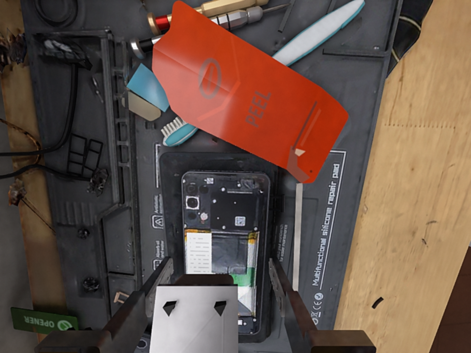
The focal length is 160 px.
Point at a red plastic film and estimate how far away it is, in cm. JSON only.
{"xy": [224, 64], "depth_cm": 12.6}
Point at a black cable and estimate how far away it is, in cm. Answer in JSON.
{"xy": [76, 178], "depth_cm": 15.0}
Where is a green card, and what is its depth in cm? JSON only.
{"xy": [28, 321], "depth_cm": 18.1}
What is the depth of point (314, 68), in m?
0.135
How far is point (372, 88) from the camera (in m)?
0.138
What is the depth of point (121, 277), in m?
0.172
